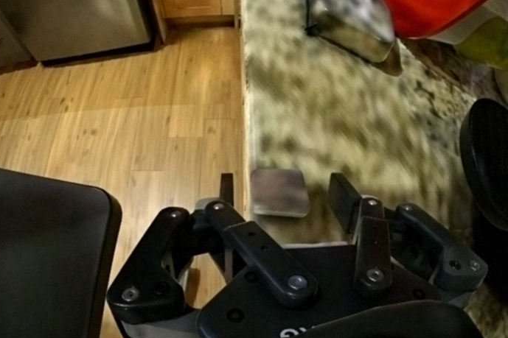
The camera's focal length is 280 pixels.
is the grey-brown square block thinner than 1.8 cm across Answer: no
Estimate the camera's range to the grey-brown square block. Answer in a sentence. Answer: The depth at the grey-brown square block is 17.0 cm.
